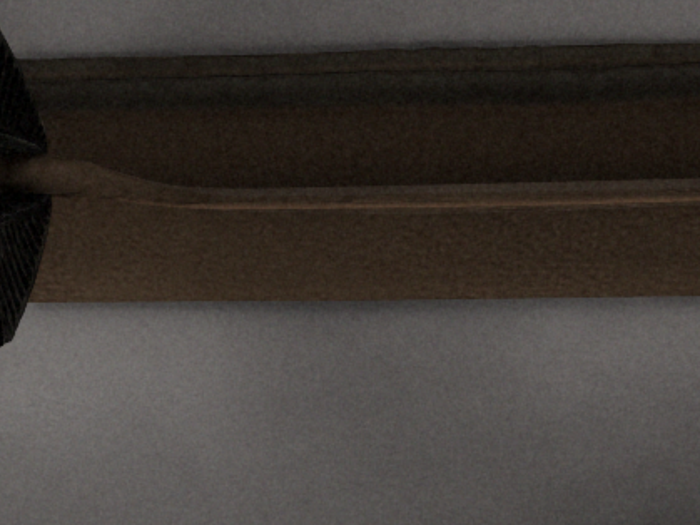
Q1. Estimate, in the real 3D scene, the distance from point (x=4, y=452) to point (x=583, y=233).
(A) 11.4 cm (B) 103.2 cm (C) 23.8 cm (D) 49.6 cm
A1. C

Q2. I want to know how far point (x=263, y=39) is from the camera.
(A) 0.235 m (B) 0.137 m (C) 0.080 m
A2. A

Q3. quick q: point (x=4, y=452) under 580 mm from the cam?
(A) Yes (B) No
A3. A

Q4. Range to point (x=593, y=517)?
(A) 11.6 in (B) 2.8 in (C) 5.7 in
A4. A

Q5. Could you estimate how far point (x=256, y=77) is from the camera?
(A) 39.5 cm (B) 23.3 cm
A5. B

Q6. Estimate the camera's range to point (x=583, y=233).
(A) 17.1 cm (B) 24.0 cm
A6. B

